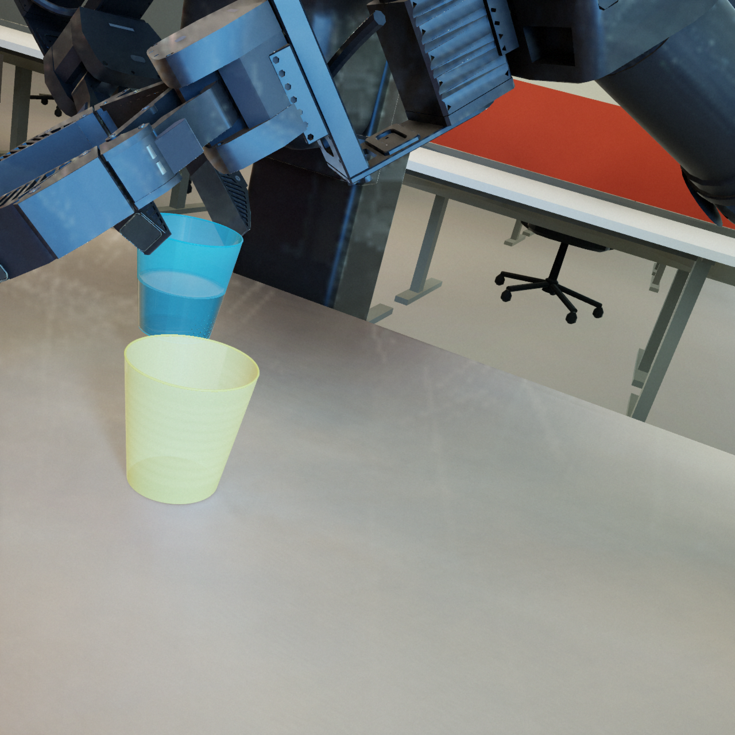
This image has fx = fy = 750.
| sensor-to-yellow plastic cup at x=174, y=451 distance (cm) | 41.6 |
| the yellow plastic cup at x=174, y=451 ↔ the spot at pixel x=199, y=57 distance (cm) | 20.8 |
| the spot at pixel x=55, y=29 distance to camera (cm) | 60.4 |
